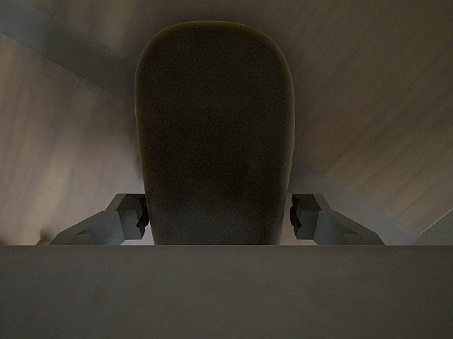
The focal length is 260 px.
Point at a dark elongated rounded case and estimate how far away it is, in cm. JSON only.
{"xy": [206, 109], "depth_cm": 9.6}
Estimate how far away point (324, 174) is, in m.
0.15
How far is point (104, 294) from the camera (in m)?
0.07
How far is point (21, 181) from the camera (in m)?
0.15
